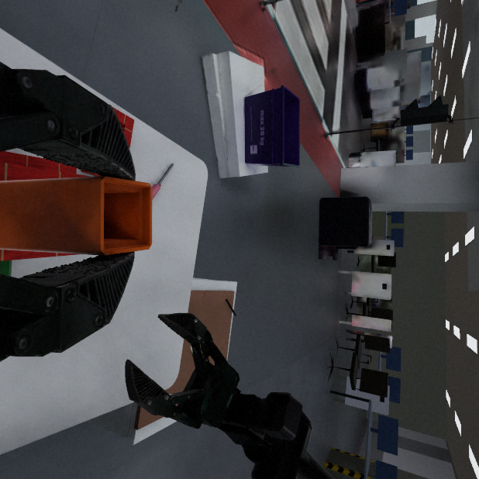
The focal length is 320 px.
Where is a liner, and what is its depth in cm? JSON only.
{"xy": [70, 214], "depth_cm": 17.1}
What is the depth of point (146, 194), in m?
0.20
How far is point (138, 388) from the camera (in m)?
0.40
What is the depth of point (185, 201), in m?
0.83
